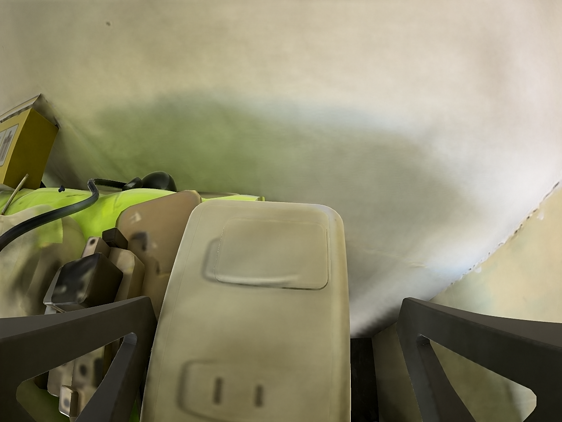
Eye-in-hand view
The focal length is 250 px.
The segment joining the spot at (412, 273) and the black cord seen at (151, 180) has a length of 19 inches.
The Euclidean distance from the spot at (239, 314) to the spot at (372, 369) measures 48 inches.
The scene depth at the black cord seen at (151, 180) is 8 inches.
From the spot at (118, 22) to the spot at (412, 334) it is 11 inches.
In camera coordinates, the spot at (412, 273) has a depth of 18 inches.
The depth of the spot at (175, 328) is 3 inches.
Measured from the camera, the spot at (118, 22) sits behind the spot at (239, 314) by 2 inches.
The vector from the spot at (324, 332) to the spot at (175, 328) has a length of 2 inches.
